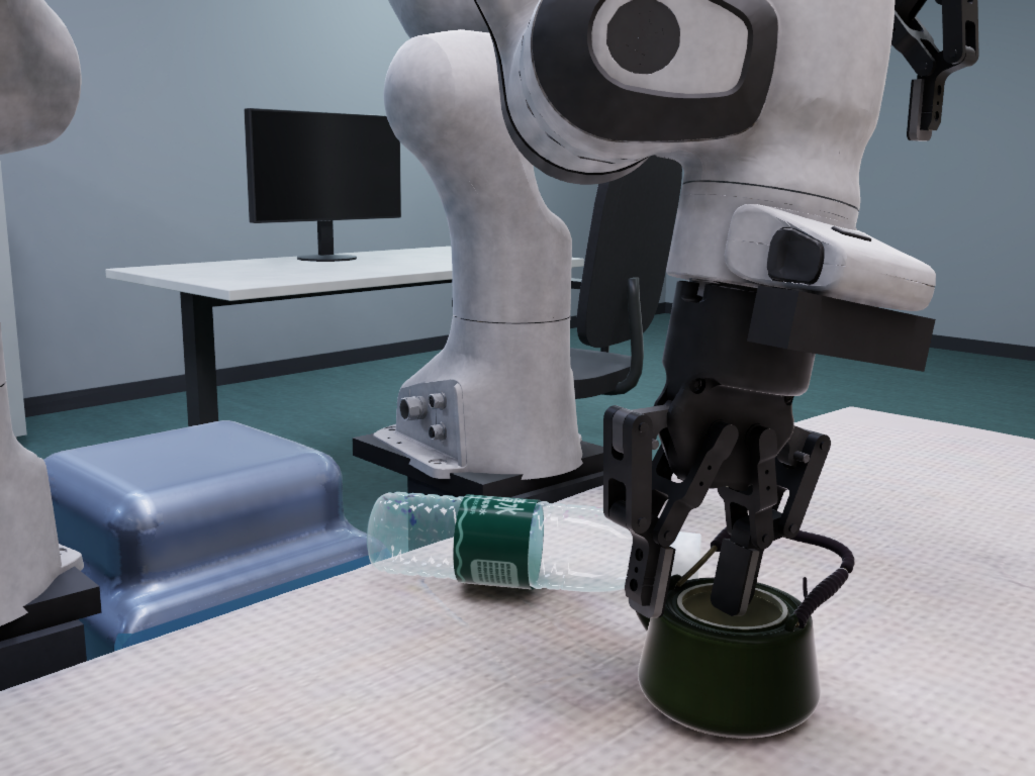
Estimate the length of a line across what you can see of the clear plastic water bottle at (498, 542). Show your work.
Real size ~ 6.0 cm
Opposite edges: (495, 585), (502, 497)
Apparent size = sqrt((502 - 495)**2 + (585 - 497)**2) = 88 px
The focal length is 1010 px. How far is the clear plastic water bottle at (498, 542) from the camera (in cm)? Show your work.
Distance = focal length * real size / apparent size = 1010 * 6.0 / 88 = 68.9 cm
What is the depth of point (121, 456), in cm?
90.4
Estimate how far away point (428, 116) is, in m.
0.813
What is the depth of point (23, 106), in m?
0.614
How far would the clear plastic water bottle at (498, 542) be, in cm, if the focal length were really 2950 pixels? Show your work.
Distance = focal length * real size / apparent size = 2950 * 6.0 / 88 = 201.1 cm
